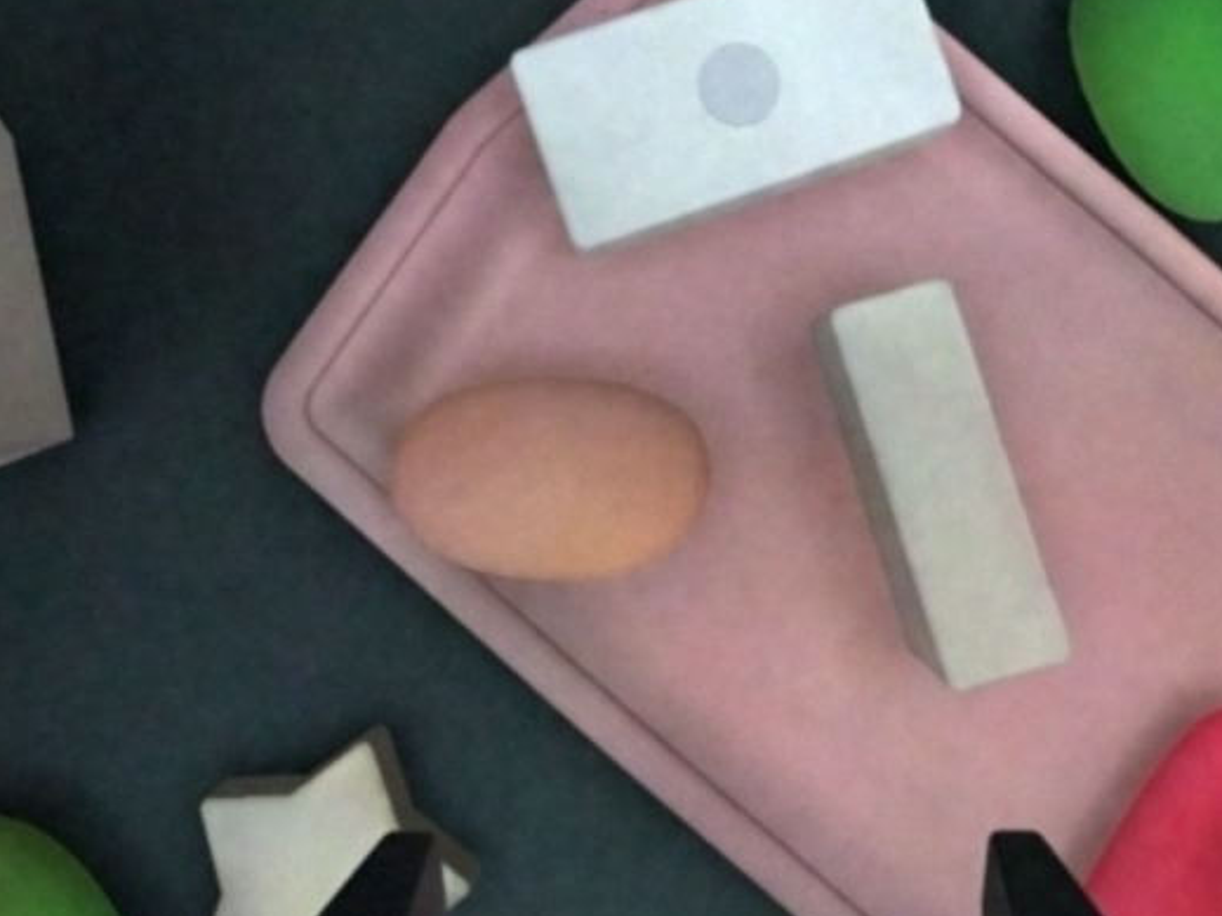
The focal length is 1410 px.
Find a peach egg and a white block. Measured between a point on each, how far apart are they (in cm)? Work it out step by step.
Peach egg: at (460, 483), depth ~ 24.8 cm
White block: at (747, 104), depth ~ 26.3 cm
Gap across the image ~ 8.5 cm
Depth gap = 26.3 - 24.8 = 1.5 cm
Distance = sqrt(gap across the image**2 + depth gap**2) = sqrt(8.5**2 + 1.5**2) = 8.6 cm
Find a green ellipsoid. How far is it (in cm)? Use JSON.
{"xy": [1173, 78], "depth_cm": 27.1}
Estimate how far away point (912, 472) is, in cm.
24.9
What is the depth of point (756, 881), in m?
0.271
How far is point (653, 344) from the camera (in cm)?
28.2
